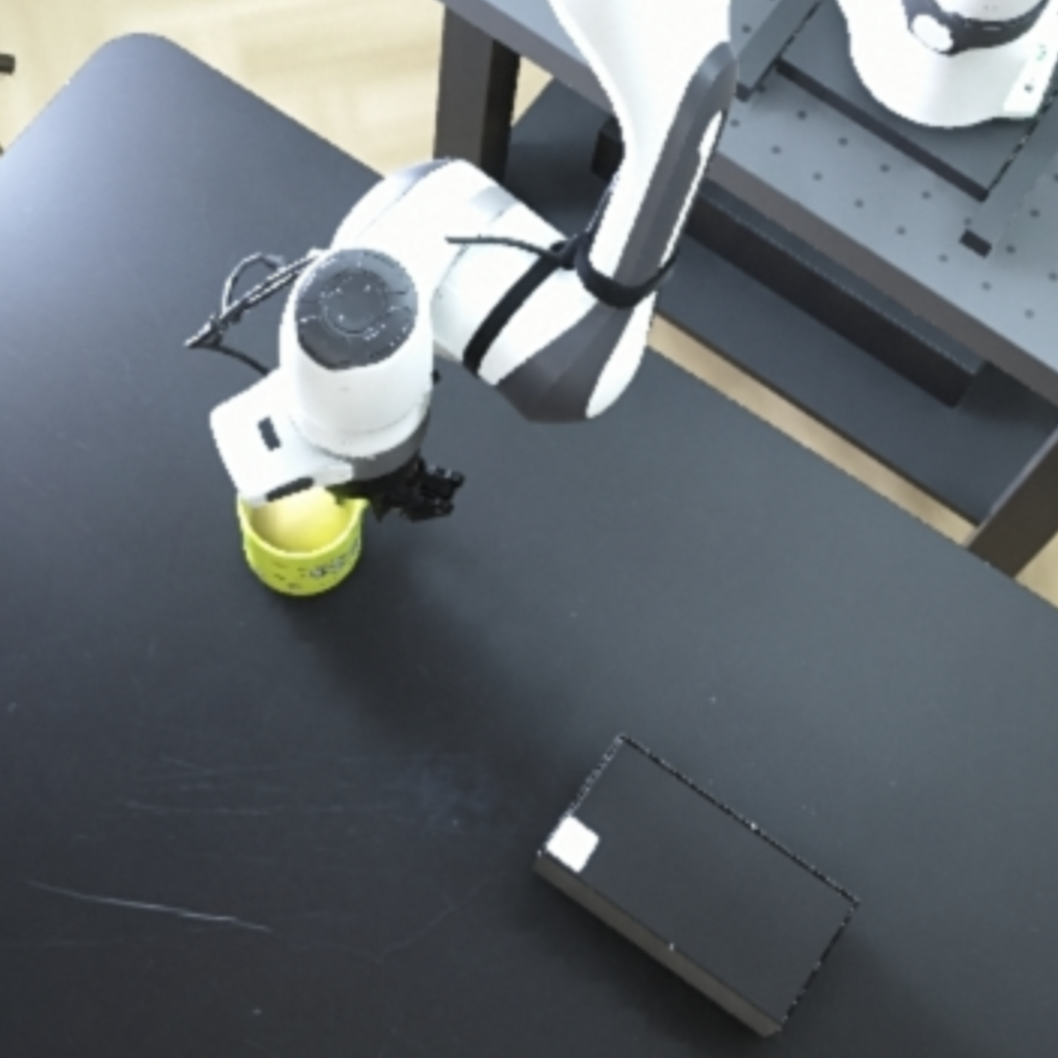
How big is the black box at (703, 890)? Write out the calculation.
Real size ≈ 19.8 cm
Edges: (576, 799), (817, 973)
Size in pixels = √((817 - 576)² + (973 - 799)²) = 297 px
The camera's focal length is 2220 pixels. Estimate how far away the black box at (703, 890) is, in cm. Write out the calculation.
Distance from the camera = focal length × real size / size in pixels = 2220 × 19.8 / 297 = 148.0 cm
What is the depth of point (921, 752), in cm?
163.5
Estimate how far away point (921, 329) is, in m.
2.328
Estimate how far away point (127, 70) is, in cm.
178.9
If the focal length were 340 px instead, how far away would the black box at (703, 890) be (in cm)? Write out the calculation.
Distance from the camera = focal length × real size / size in pixels = 340 × 19.8 / 297 = 22.7 cm
